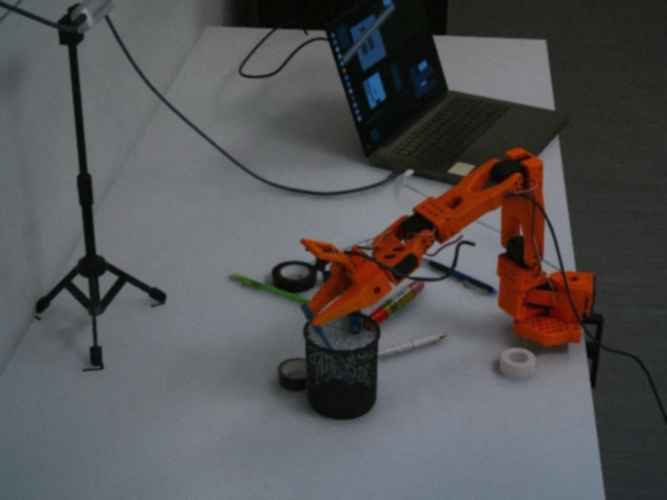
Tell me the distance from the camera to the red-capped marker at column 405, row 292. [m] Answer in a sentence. The distance between the lens and the red-capped marker at column 405, row 292 is 1.71 metres.
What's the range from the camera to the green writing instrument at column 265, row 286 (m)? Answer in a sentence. From where the picture was taken, the green writing instrument at column 265, row 286 is about 1.75 metres away.
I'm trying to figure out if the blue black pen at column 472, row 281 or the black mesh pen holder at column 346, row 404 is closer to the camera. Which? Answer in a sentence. Of the blue black pen at column 472, row 281 and the black mesh pen holder at column 346, row 404, the one in front from the camera's view is the black mesh pen holder.
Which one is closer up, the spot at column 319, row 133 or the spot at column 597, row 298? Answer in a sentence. Comparing how far the spot at column 319, row 133 and the spot at column 597, row 298 are from the camera, the nearer is the spot at column 319, row 133.
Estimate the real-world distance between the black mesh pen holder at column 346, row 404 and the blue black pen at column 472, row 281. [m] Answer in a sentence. Between the black mesh pen holder at column 346, row 404 and the blue black pen at column 472, row 281, the distance is 0.36 metres.
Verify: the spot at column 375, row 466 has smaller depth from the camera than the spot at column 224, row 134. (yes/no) yes
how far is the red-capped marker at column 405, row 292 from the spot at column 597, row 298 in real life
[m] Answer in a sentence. A straight line from the spot at column 597, row 298 to the red-capped marker at column 405, row 292 would be 1.54 metres long.
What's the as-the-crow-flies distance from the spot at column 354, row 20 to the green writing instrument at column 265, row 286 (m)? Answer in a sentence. The distance from the spot at column 354, row 20 to the green writing instrument at column 265, row 286 is 0.58 metres.
